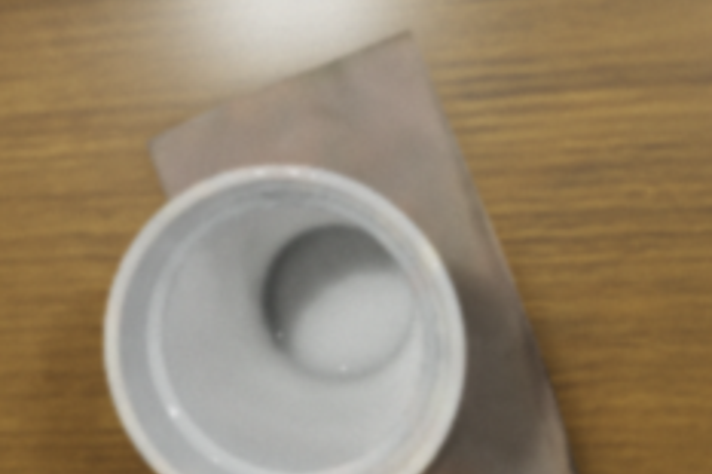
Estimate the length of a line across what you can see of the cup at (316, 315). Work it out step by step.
Real size ≈ 8.9 cm
Edges: (159, 473), (412, 220)
Apparent size = √((412 − 159)² + (473 − 220)²) = 358 px
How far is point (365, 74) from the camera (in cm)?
44.1
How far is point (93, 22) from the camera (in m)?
0.465
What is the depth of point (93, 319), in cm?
47.3
